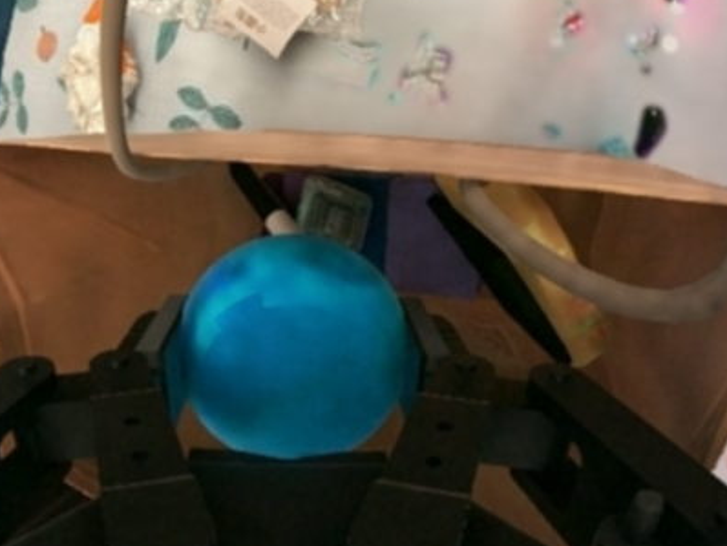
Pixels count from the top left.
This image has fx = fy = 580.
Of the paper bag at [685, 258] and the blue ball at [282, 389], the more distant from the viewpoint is the paper bag.
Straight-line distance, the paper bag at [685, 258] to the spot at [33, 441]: 17.2 cm.
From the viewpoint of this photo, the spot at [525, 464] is 11.1 cm away.
